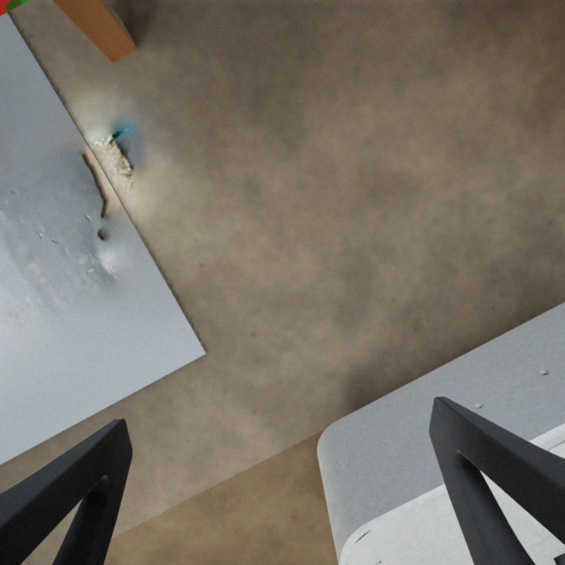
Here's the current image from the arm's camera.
**Question:** Say whether the surface at column 98, row 279 is located less than 300 mm from the camera that shot this. Write 1 for yes and 0 for no.
**Answer:** 0

**Question:** Pick the nearer of the surface at column 552, row 513 and the surface at column 441, row 409.
**Answer:** The surface at column 552, row 513

**Question:** How far into the scene is the surface at column 129, row 226, counting from the camera? I need it in millimetres.
**Answer:** 546 mm

**Question:** 200 mm — is the surface at column 460, row 402 closer than that to the camera? Write 1 for yes and 0 for no.
**Answer:** 0

**Question:** Looking at this photo, would you say the surface at column 410, row 452 is nearer to the camera than the surface at column 102, row 223? Write 1 for yes and 0 for no.
**Answer:** 1

